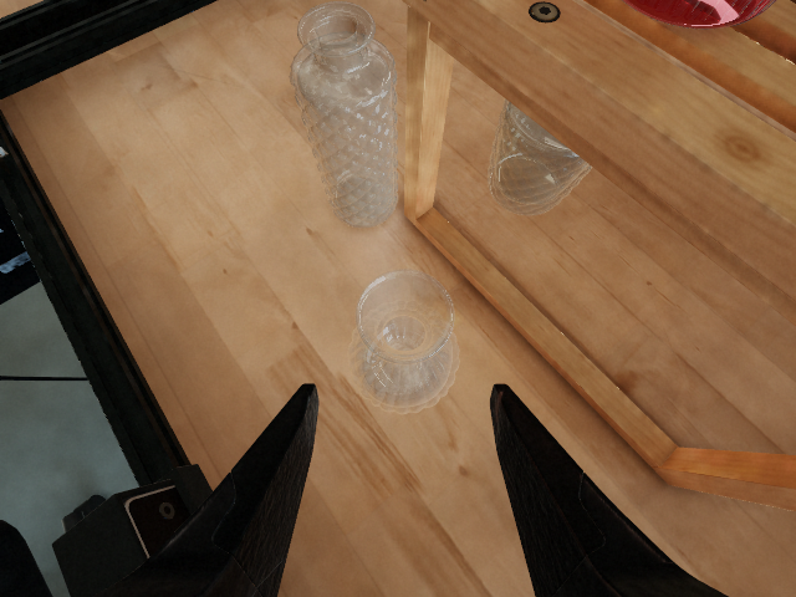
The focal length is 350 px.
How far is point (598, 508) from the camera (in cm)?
7.4
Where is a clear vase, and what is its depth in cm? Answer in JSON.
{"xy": [418, 311], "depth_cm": 15.3}
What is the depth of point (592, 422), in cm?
22.6
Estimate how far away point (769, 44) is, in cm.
11.0
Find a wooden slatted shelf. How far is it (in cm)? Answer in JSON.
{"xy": [646, 137], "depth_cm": 9.8}
